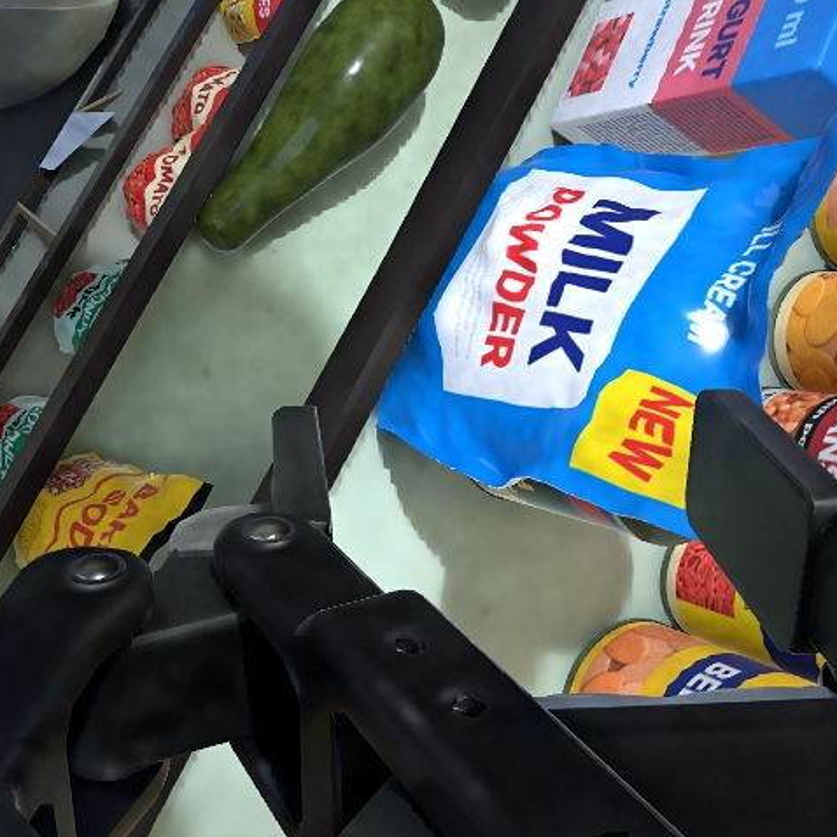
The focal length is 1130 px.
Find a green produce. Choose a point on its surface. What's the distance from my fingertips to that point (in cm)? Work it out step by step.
Where the fingertips would meet: at (499, 445), depth ≈ 17.2 cm
Green produce: at (368, 88), depth ≈ 63.1 cm
Ahead = object depth − fingertip depth = 63.1 − 17.2 = 45.9 cm
Right of the fingertips ≈ 0.9 cm
Down from the fingertips ≈ -17.1 cm
Straight-line distance = √(ahead² + right² + down²) = √(45.9² + 0.9² + (-17.1)²) = 49.0 cm
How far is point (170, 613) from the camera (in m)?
0.117
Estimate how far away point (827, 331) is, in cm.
43.0
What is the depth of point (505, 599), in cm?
41.2
